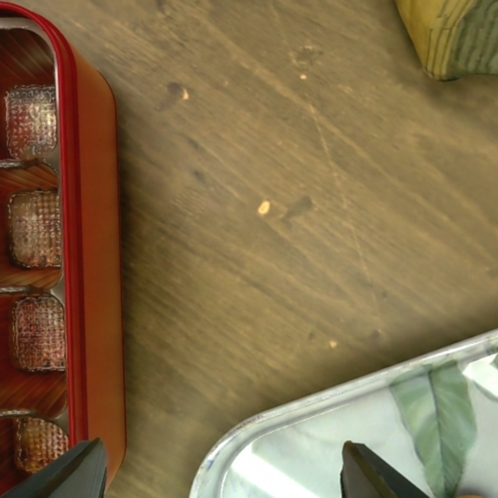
Input: Quick check: the red box near column 98, row 396 or the spot at column 163, row 433, which is closer to the claw?
Output: red box near column 98, row 396
Input: For the next grasp on the spot at column 404, row 411, shift left or shift right?
Output: right
Input: Hey, is the spot at column 246, row 433 within 20 cm of your fingertips right now? Answer yes or no.
Output: yes
